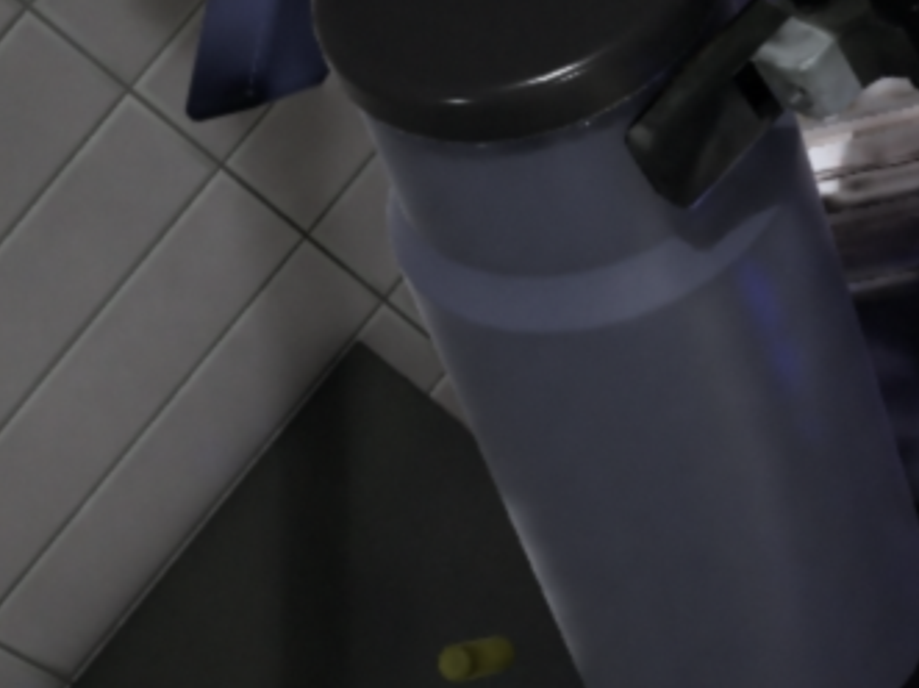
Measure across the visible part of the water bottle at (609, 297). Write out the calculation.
Actual span: about 8.0 cm
Opposite edges: (441, 358), (827, 220)
Span in the image = sqrt((827 - 441)^2 + (358 - 220)^2) = 410 px
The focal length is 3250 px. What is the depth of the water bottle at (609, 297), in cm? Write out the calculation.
Depth = focal length * actual span / span in the image = 3250 * 8.0 / 410 = 63.4 cm
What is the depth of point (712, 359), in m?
0.62
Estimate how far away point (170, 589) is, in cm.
149.7
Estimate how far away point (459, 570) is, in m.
1.44
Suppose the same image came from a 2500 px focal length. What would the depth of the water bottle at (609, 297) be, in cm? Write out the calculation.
Depth = focal length * actual span / span in the image = 2500 * 8.0 / 410 = 48.8 cm
